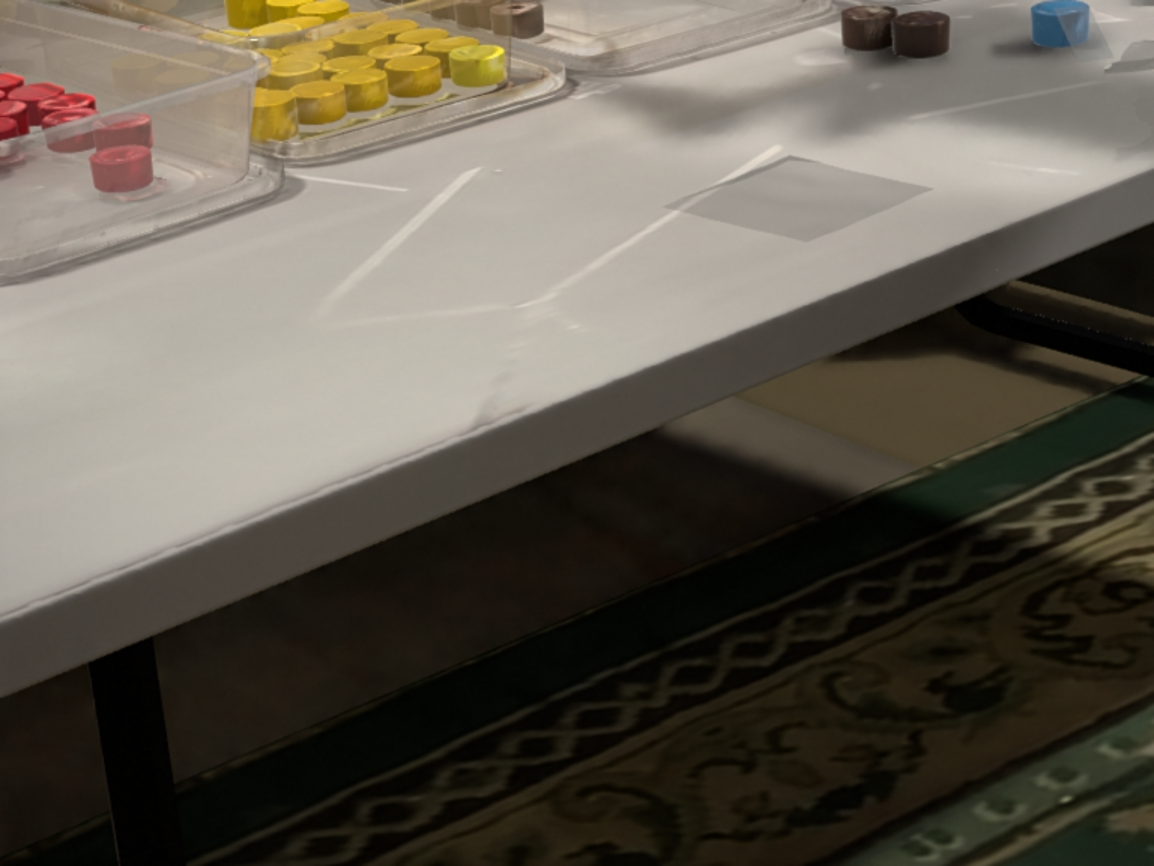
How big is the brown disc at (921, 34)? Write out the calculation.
Physical size ≈ 2.0 cm
Edge pixels: (892, 34), (951, 34)
Size in the image = 951 − 892 = 59 px
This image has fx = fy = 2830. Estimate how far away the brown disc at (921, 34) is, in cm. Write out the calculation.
Depth = focal length × physical size ÷ size in the image = 2830 × 2.0 ÷ 59 = 95.9 cm
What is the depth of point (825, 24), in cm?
99.8
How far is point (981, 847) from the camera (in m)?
1.11
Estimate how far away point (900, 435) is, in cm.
149.8
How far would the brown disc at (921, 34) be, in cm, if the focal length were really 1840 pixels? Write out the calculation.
Depth = focal length × physical size ÷ size in the image = 1840 × 2.0 ÷ 59 = 62.4 cm
